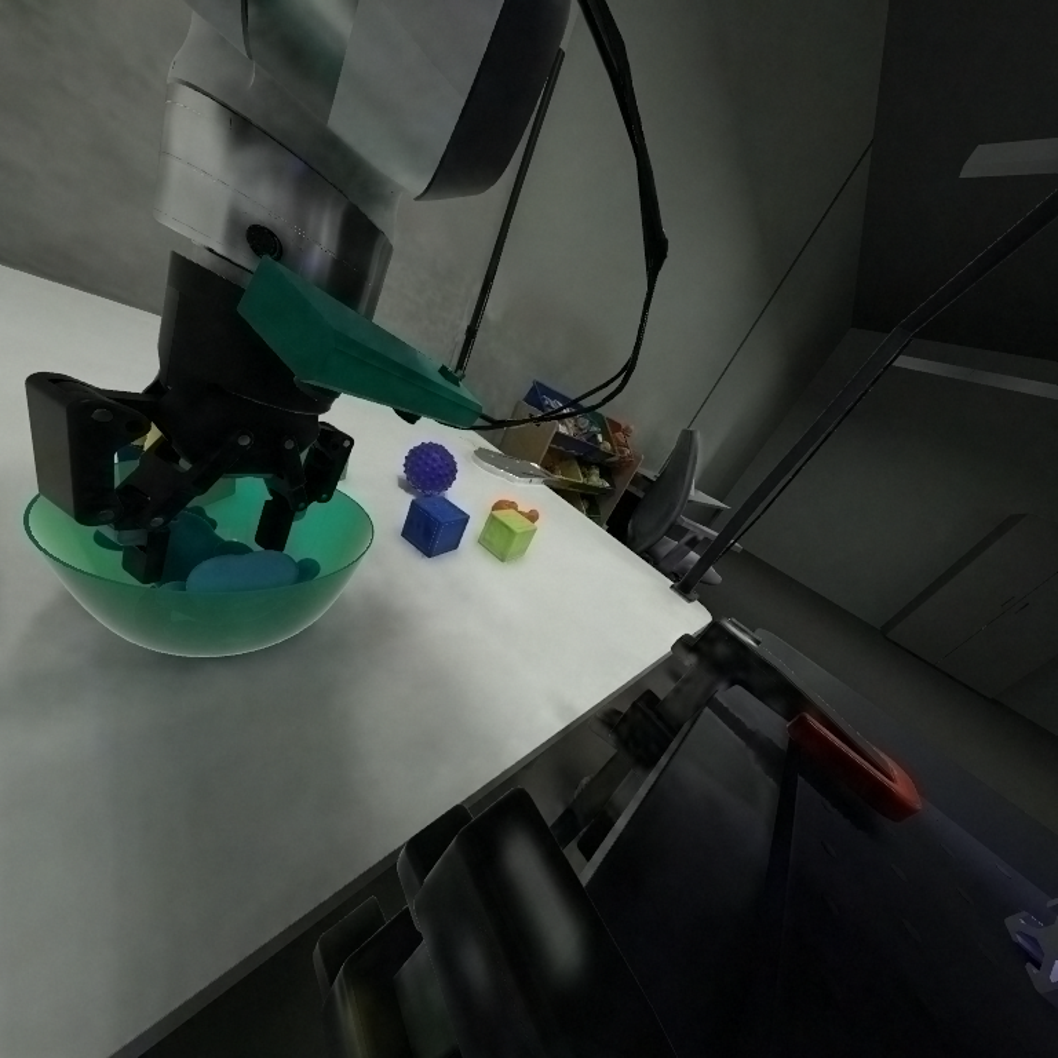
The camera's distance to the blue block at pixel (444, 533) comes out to 0.38 metres.
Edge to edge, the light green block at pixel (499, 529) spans 0.07 metres.
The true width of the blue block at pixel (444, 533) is 0.07 metres.
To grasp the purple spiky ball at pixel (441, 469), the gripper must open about 0.08 metres.
